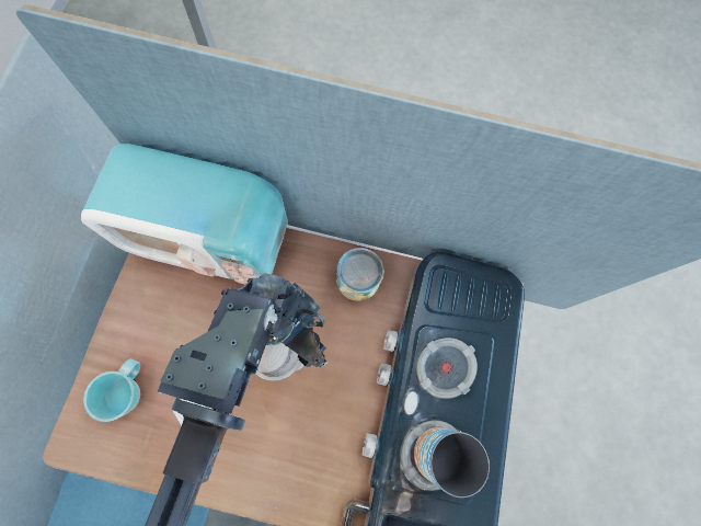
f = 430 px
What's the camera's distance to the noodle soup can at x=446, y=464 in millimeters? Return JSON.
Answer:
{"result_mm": 520}
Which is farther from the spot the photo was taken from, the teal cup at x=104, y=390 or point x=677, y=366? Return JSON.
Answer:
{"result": "point x=677, y=366"}
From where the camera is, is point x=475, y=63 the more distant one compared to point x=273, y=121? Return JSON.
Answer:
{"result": true}
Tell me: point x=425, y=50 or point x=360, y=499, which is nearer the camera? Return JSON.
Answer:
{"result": "point x=360, y=499"}
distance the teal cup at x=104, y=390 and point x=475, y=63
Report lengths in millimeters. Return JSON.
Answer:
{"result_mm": 1596}
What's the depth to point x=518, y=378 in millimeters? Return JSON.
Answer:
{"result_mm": 1264}
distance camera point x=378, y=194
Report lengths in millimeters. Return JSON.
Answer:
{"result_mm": 517}
